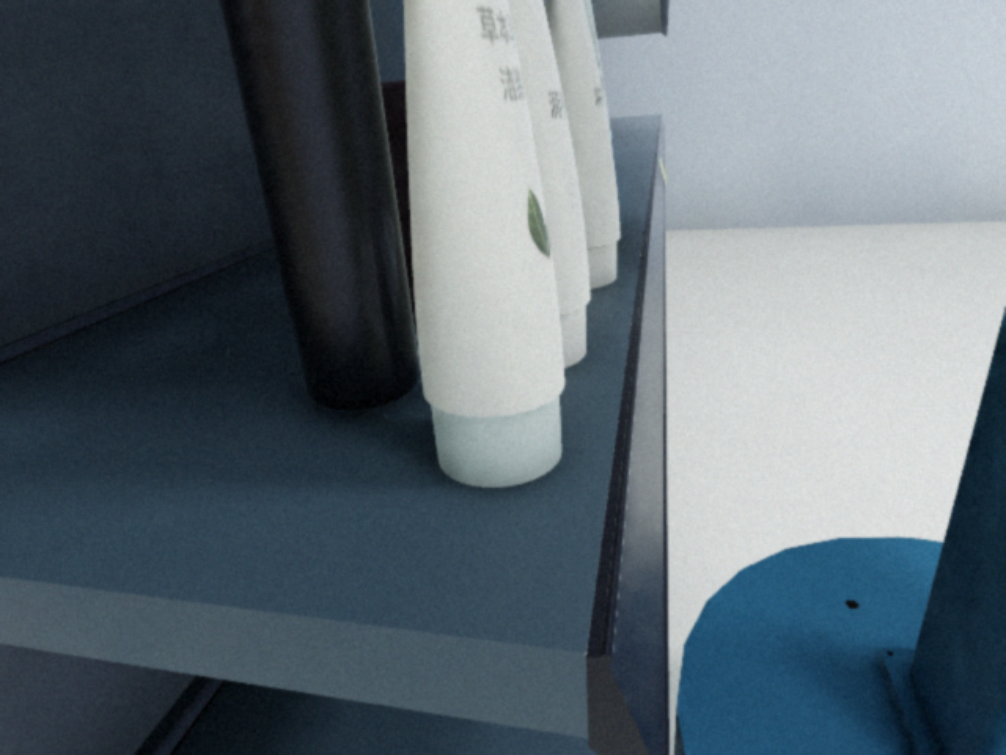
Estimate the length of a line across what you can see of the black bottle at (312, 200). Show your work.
True span: about 4.3 cm
Endpoints: (265, 211), (394, 183)
Span in the image = sqrt((394 - 265)^2 + (211 - 183)^2) = 132 px
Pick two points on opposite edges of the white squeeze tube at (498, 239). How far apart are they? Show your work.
True span: about 3.5 cm
Endpoints: (412, 247), (548, 235)
Span in the image = sqrt((548 - 412)^2 + (247 - 235)^2) = 137 px
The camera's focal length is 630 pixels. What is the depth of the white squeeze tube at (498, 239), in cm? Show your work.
Distance = focal length * true span / span in the image = 630 * 3.5 / 137 = 16.1 cm
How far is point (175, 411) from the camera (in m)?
0.24
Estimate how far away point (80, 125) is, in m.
0.38
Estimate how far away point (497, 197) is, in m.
0.14
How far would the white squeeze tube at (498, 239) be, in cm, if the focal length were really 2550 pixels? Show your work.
Distance = focal length * true span / span in the image = 2550 * 3.5 / 137 = 65.1 cm
